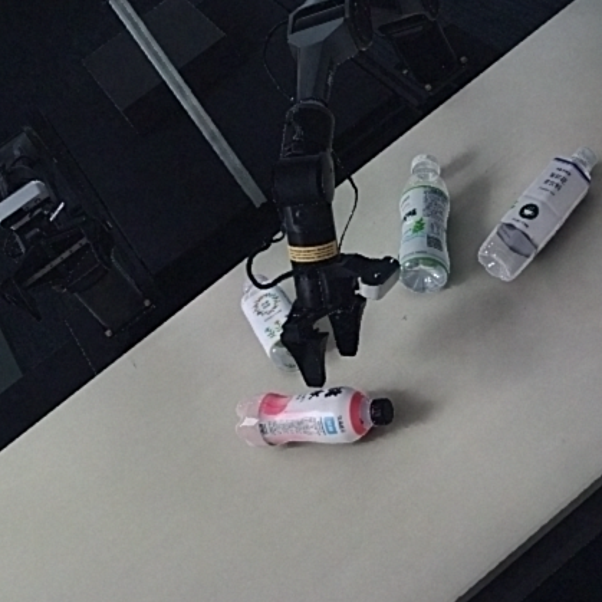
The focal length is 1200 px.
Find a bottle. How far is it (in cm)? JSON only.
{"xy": [329, 417], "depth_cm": 141.4}
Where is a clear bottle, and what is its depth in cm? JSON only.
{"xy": [529, 233], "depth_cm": 149.7}
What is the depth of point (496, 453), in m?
1.355
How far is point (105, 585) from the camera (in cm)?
146.5
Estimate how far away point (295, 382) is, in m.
1.563
